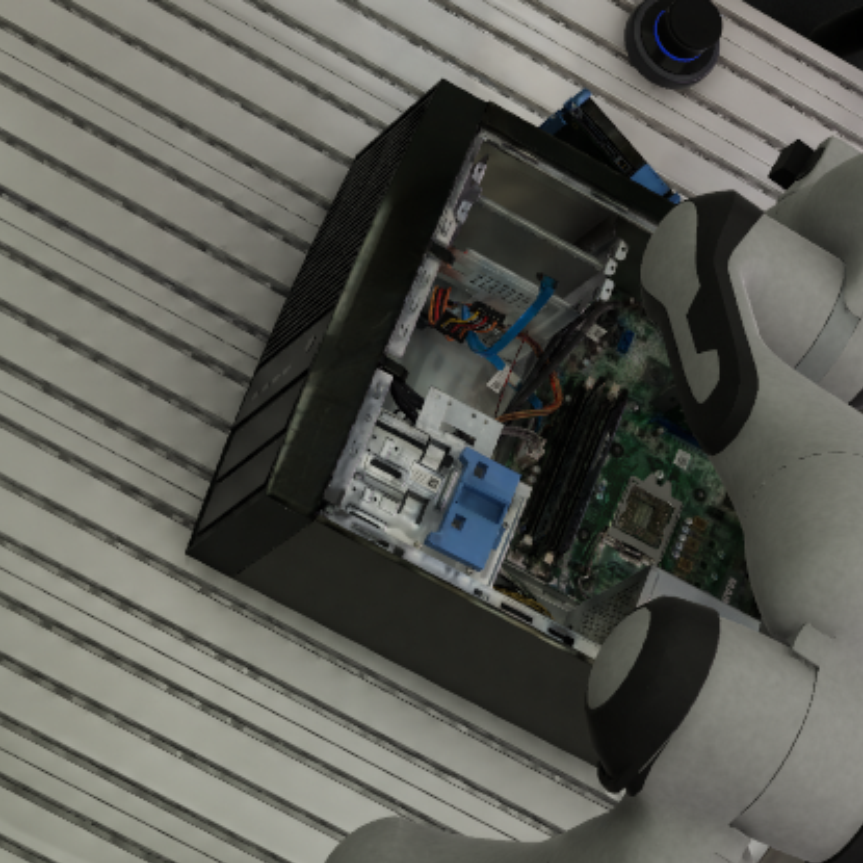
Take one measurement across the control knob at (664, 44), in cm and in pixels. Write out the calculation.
Physical size ≈ 7.5 cm
Opposite edges: (625, 44), (719, 44)
Size in the image = 719 − 625 = 94 px
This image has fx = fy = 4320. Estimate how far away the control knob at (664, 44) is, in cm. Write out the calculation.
Depth = focal length × physical size / size in the image = 4320 × 7.5 / 94 = 344.7 cm
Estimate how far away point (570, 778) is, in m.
3.246
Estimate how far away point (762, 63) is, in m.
3.465
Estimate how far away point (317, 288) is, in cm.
316.5
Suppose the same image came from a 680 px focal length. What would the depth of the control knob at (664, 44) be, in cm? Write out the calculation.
Depth = focal length × physical size / size in the image = 680 × 7.5 / 94 = 54.3 cm
